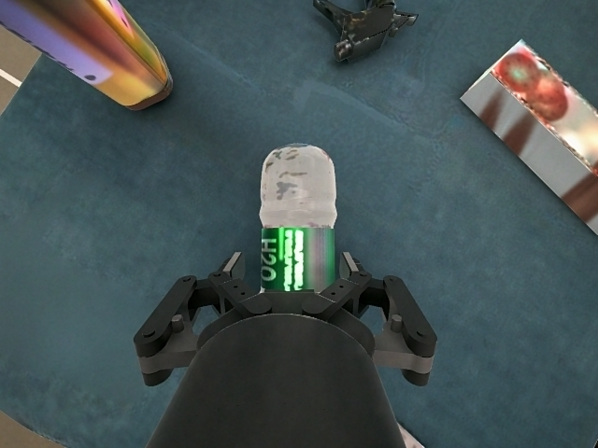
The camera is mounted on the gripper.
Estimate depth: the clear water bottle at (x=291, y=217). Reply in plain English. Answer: Its depth is about 163 mm.
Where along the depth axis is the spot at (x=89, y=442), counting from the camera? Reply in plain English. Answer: Close to 217 mm.
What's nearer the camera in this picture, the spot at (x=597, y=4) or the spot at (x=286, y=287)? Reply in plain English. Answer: Pretty sure it's the spot at (x=286, y=287).
